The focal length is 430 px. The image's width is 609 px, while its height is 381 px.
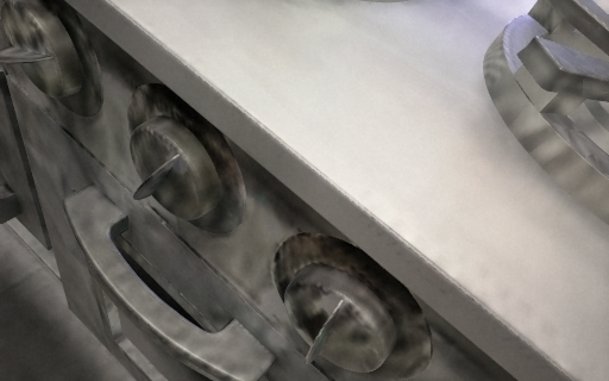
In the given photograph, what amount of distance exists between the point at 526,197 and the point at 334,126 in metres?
0.060

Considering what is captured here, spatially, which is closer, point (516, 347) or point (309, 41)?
point (516, 347)

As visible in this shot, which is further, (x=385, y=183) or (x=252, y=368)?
(x=252, y=368)

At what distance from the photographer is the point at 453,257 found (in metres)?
0.102

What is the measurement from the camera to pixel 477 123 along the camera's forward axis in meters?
0.142

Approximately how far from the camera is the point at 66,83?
0.161 metres

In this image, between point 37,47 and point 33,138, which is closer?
point 37,47

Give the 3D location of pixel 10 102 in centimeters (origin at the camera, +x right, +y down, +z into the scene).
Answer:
(-15.6, -4.6, 22.8)

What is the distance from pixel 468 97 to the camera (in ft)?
0.494

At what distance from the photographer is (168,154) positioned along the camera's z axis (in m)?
0.139

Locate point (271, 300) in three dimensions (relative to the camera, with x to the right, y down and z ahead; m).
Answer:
(-0.013, 0.043, 0.167)

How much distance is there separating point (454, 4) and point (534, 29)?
0.038m

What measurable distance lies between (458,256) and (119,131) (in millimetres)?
136

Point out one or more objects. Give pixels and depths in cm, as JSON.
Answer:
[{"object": "stove knob", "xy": [182, 158], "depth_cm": 13.6}, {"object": "oven door", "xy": [79, 197], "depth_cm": 20.6}]

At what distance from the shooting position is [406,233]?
0.336ft

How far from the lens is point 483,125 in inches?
5.60

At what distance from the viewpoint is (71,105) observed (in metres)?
0.184

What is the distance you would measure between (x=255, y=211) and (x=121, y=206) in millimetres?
96
